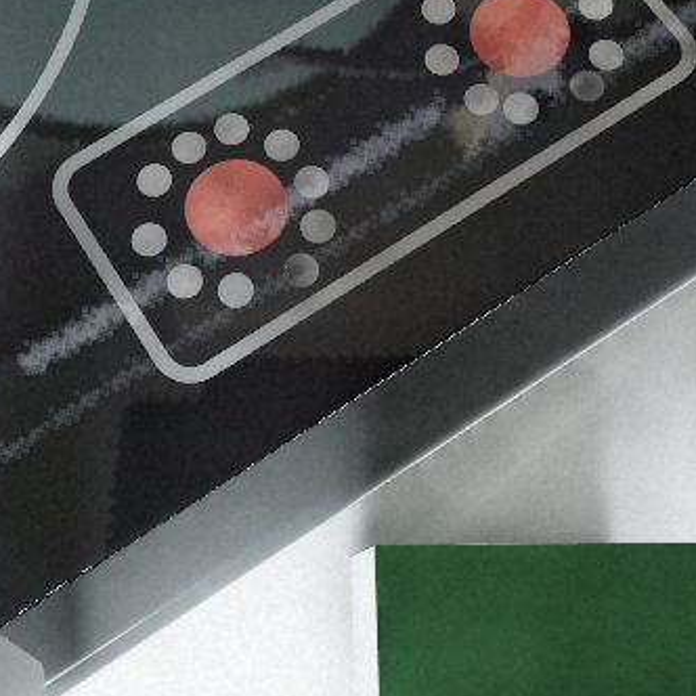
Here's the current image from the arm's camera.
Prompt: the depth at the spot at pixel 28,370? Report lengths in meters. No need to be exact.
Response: about 0.09 m

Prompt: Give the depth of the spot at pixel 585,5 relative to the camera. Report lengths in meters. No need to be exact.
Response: about 0.10 m

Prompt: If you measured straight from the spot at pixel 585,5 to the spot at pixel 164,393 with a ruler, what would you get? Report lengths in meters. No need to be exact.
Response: about 0.06 m

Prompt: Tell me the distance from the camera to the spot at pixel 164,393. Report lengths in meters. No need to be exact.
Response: about 0.09 m

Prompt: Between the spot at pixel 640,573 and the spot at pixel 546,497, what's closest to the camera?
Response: the spot at pixel 640,573

